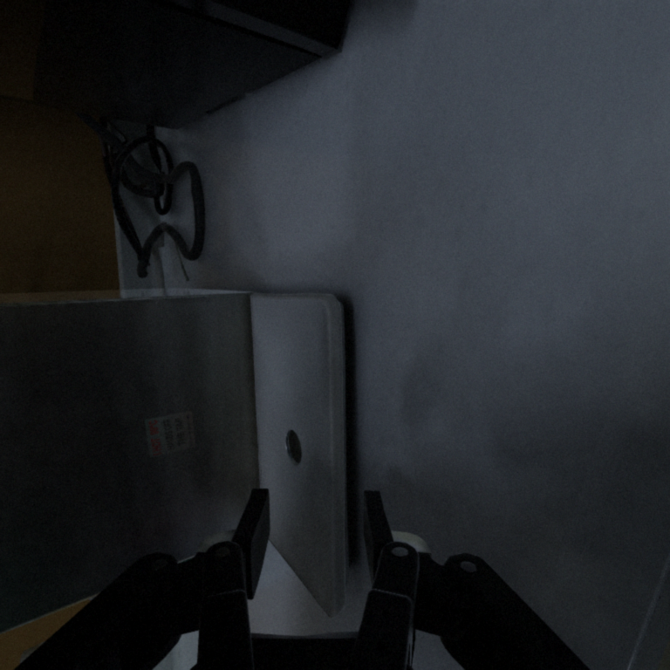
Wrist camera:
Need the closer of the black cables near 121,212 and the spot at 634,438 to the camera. The spot at 634,438.
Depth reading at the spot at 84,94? About 321 mm.
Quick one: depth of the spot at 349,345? About 225 mm.
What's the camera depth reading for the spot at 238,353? About 279 mm.
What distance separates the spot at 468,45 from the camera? About 147 mm.
